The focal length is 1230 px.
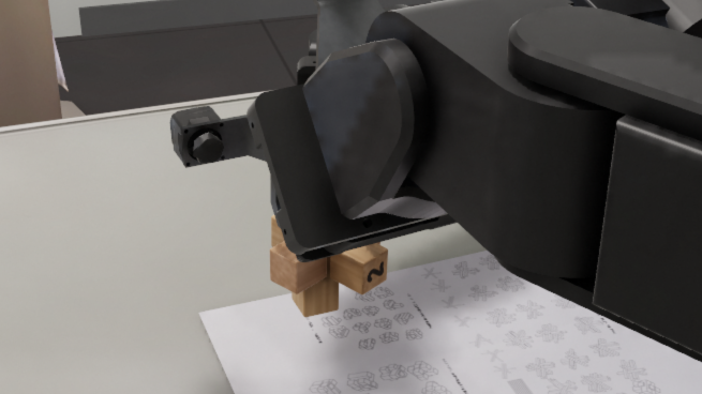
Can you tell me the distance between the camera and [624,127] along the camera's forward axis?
333 millimetres

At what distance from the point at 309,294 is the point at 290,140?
0.137 meters

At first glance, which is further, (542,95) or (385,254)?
(385,254)

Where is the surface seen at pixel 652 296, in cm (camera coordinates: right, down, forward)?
(8.5, 2.8, 34.7)

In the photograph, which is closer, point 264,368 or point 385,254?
point 385,254

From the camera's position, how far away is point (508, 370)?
2.615 feet

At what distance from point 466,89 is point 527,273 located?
0.061 meters

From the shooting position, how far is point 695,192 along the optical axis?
32.4 centimetres

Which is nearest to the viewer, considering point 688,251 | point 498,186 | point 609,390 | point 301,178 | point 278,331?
point 688,251

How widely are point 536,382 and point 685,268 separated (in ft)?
1.518

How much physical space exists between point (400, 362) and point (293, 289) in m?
0.234

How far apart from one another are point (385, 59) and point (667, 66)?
0.097 m

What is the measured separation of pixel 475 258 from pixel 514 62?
1.846 feet

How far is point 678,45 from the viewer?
0.355m

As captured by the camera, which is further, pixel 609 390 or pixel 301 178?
pixel 609 390

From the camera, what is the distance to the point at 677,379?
2.590 feet

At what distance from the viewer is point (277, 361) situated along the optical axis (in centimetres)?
80.6

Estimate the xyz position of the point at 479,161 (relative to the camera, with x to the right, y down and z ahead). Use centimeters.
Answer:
(3.9, -1.1, 37.8)

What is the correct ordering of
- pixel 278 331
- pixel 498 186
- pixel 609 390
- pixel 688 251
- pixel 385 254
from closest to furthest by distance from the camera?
1. pixel 688 251
2. pixel 498 186
3. pixel 385 254
4. pixel 609 390
5. pixel 278 331

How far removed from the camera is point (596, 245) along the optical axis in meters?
0.369

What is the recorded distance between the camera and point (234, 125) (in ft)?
2.316

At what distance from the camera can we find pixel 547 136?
35.2cm

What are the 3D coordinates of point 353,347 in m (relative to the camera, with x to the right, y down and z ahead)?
(0.001, 0.100, 0.819)
